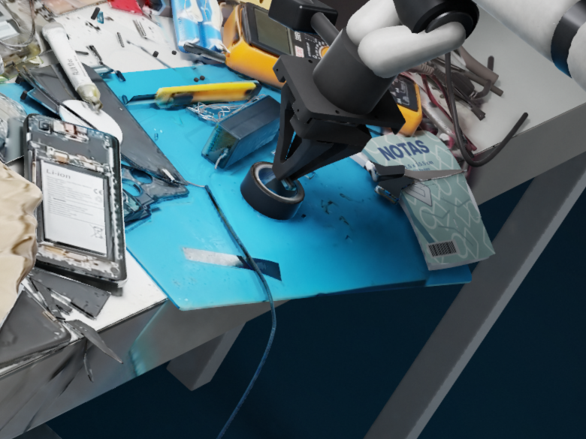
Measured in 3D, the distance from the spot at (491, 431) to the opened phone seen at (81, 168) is 157 cm.
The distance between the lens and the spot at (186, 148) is 220 cm.
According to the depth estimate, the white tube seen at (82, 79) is 217 cm from the camera.
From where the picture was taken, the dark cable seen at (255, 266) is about 211 cm away.
